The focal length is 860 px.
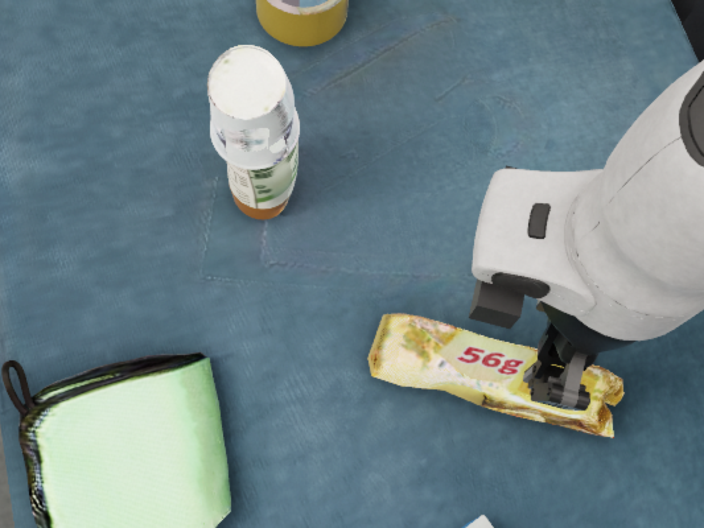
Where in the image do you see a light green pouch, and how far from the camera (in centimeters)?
(149, 473), 66.7 centimeters

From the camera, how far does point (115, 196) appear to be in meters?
0.787

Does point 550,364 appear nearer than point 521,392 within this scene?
Yes

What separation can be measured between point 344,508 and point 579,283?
1.133 feet

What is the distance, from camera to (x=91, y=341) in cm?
74.0

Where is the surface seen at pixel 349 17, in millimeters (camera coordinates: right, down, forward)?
(-3, -248, 870)

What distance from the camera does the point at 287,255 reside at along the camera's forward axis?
2.554 ft

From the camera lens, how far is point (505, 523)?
711 mm

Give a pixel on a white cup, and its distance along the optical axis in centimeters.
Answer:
[255, 108], 60.4 centimeters

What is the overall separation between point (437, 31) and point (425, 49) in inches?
1.02

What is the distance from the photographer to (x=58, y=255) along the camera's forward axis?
2.506 feet

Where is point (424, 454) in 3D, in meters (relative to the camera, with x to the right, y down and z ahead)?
(0.061, 0.161, 0.726)

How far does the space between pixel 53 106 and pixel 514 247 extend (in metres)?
0.527

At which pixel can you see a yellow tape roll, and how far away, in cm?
[274,21], 82.9 cm

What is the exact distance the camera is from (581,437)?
2.428 ft

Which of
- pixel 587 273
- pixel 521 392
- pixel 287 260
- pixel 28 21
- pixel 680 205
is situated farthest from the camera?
pixel 28 21

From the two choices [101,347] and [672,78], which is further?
[672,78]

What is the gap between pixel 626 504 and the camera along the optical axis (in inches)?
28.47

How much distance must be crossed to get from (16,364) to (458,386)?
358 mm

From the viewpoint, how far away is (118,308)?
75.1 centimetres
